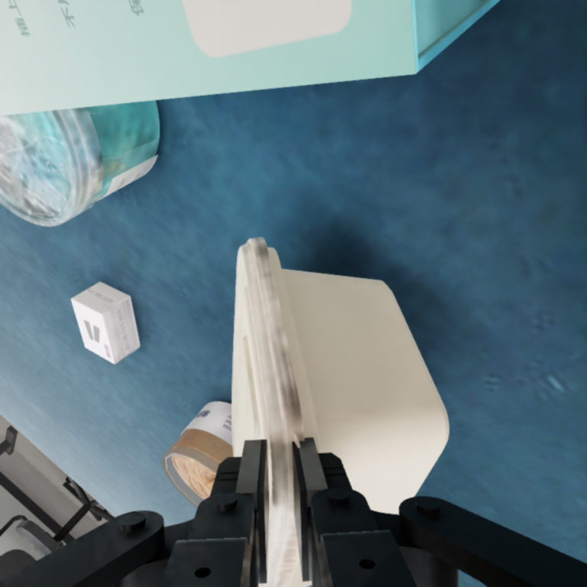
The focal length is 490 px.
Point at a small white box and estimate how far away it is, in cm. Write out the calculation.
Location: (103, 322)
Endpoints: (96, 283), (119, 361)
Span in the image = √((119 − 96)² + (361 − 283)²) = 81 px
Real span ≈ 6.7 cm
Depth = focal length × real span ÷ span in the image = 490 × 6.7 ÷ 81 = 40.5 cm
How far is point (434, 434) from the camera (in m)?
0.174
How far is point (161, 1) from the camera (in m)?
0.117
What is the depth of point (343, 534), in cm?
8.4
